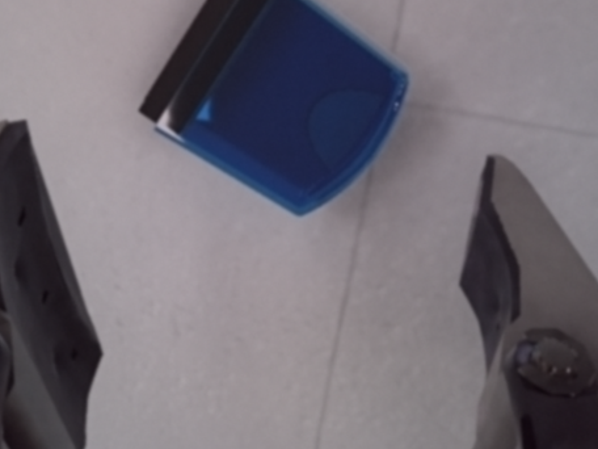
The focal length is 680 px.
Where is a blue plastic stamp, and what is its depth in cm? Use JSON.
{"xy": [259, 89], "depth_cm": 16.1}
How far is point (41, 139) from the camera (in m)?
0.20
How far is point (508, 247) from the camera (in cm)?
10.0
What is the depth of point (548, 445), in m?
0.07
